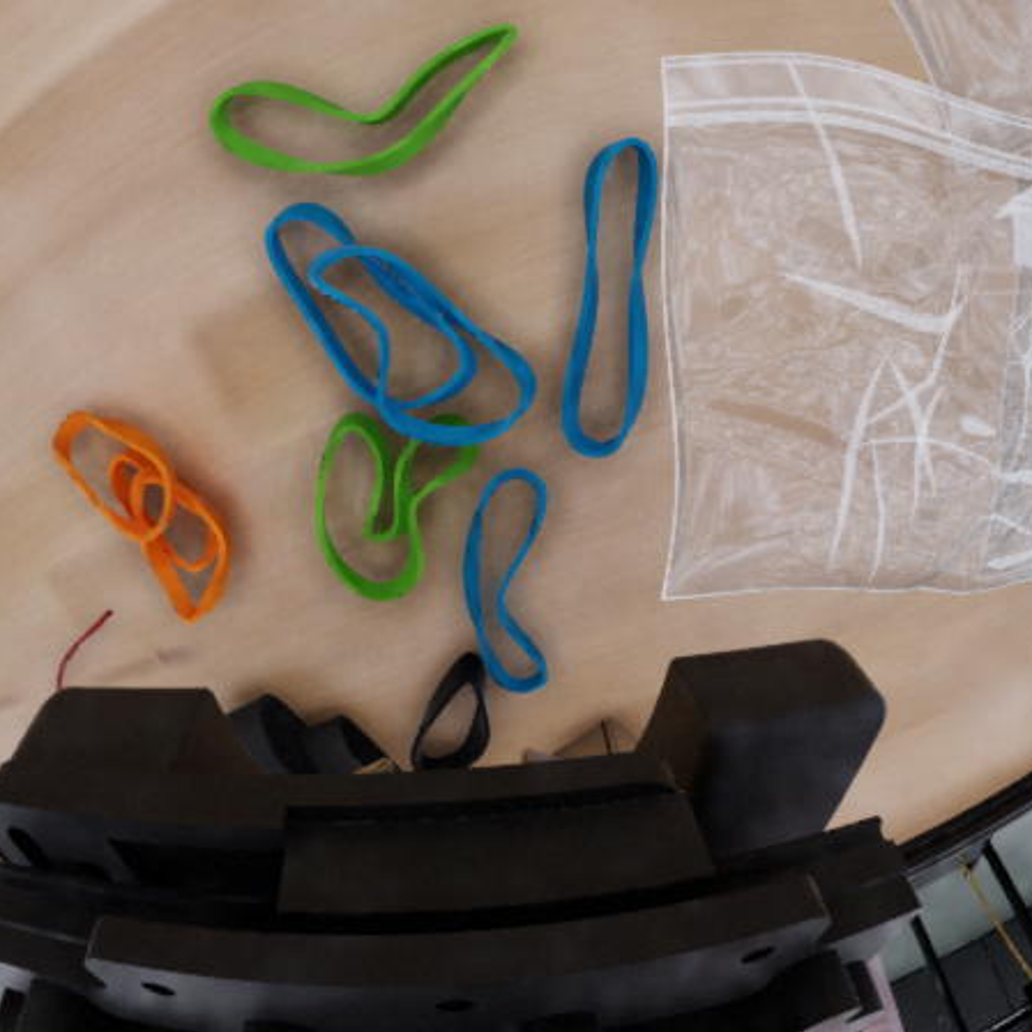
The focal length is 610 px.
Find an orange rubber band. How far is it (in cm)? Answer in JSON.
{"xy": [125, 436], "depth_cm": 14.8}
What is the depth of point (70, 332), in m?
0.14
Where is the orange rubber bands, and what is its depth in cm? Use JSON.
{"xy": [178, 597], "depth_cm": 16.3}
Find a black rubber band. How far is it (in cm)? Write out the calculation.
Location: (477, 745)
Edge pixels: (426, 705), (490, 728)
Span in pixels = √((490 - 426)² + (728 - 705)²) = 68 px
True span ≈ 2.3 cm
Distance from the camera = focal length × true span / span in pixels = 610 × 2.3 / 68 = 20.6 cm
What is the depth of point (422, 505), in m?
0.17
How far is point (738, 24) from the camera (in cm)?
10.1
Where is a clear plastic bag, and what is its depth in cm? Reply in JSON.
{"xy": [941, 339], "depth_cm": 11.5}
